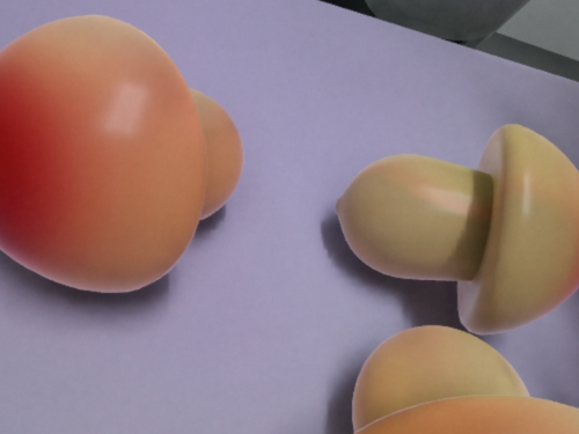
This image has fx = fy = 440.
hey which is further back, the spot at pixel (61, 237) or the mushroom near (491, 256)
The mushroom near (491, 256).
Am I right that the spot at pixel (573, 410) is closer to the camera than the spot at pixel (519, 141), or not?
Yes.
Do you think the spot at pixel (439, 341) or the spot at pixel (470, 318) is closer to the camera?
The spot at pixel (439, 341).
